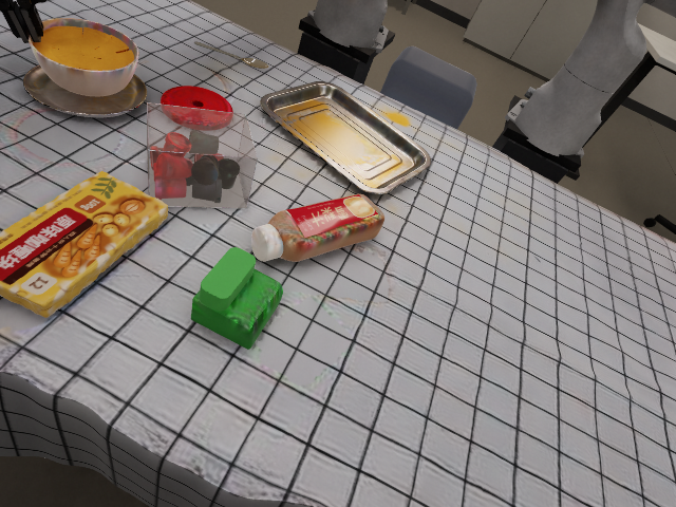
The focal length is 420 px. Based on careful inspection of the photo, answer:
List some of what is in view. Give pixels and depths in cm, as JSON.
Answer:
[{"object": "clear plastic box", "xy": [185, 145], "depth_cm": 43.7}, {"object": "bowl", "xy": [102, 83], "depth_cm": 51.1}, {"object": "green toy block", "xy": [225, 295], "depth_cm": 36.0}, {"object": "bottle", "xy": [338, 227], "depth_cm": 48.2}, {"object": "silver metal tray", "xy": [364, 163], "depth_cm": 65.6}]

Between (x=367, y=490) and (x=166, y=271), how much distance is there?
10.78 inches

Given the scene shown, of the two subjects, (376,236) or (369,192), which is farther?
(369,192)

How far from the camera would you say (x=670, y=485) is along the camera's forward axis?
1.469 feet

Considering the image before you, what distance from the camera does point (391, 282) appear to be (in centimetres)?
51.0

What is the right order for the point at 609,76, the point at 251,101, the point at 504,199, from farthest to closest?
the point at 609,76 → the point at 504,199 → the point at 251,101

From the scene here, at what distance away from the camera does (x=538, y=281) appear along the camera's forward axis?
0.604 metres

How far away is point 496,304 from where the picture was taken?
0.544 meters

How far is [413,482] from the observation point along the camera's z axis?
1.180 feet

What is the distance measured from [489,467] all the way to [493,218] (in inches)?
15.53

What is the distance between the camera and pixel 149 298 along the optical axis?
0.398 metres

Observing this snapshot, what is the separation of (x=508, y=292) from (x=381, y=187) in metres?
0.226

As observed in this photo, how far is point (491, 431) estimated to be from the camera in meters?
0.420

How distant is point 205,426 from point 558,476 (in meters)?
0.337

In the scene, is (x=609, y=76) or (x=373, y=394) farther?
(x=609, y=76)

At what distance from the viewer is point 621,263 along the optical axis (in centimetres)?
70.9

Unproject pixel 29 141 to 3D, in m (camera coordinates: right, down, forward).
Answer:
(-0.348, -0.127, 0.476)

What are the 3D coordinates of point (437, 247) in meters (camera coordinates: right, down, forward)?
(0.137, -0.008, 0.581)
